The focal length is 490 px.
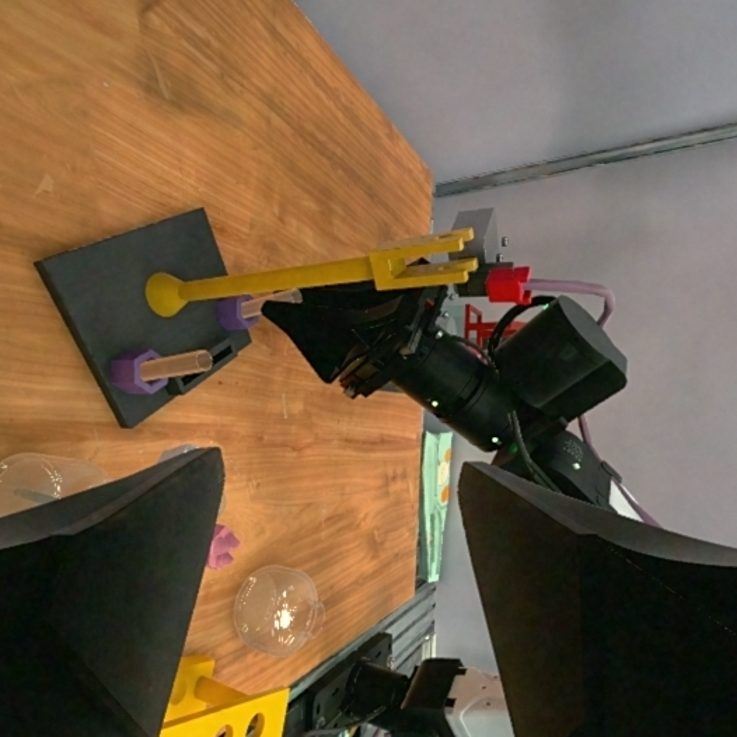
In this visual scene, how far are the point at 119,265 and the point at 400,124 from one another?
1.857 feet

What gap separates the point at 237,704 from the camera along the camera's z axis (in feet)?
1.00

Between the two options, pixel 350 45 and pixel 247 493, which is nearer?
pixel 247 493

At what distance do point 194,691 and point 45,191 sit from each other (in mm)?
373

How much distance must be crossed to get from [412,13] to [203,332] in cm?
43.4

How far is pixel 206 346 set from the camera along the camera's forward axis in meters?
0.39

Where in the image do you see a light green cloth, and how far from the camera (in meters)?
(432, 537), 0.852 meters

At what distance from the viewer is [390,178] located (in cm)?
73.2

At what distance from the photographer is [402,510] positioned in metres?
0.76

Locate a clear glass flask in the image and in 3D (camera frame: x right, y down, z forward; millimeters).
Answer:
(279, 624), at (-76, 218, 405)

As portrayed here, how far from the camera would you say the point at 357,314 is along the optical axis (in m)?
0.34

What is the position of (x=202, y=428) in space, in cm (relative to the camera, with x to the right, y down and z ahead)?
(-14.0, 5.1, 40.4)

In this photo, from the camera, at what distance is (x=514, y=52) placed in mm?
614

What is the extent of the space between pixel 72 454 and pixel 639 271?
2.640ft

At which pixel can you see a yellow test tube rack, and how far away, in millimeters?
(194,676), 367 millimeters

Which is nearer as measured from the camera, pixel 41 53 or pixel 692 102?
pixel 41 53

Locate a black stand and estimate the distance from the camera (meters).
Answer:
[181, 310], 0.373 meters

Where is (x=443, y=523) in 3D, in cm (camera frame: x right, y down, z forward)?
(13.3, 28.0, 87.7)

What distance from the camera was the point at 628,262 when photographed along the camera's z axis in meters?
0.80

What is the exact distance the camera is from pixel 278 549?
0.49 meters
